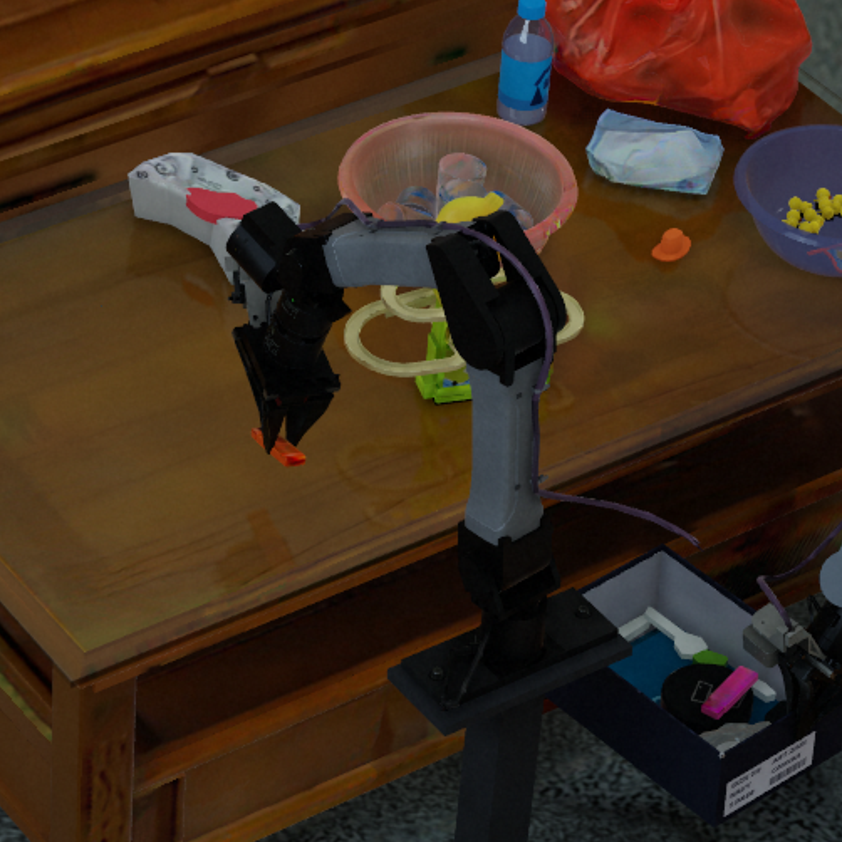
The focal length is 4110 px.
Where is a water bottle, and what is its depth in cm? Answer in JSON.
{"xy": [532, 79], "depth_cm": 467.5}
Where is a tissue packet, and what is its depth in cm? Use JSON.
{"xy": [619, 138], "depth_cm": 465.3}
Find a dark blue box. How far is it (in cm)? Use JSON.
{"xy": [780, 757], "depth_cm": 413.2}
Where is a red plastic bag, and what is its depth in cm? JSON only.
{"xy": [720, 2], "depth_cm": 464.4}
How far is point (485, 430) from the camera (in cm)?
384.0
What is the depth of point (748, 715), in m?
4.211
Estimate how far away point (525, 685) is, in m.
3.960
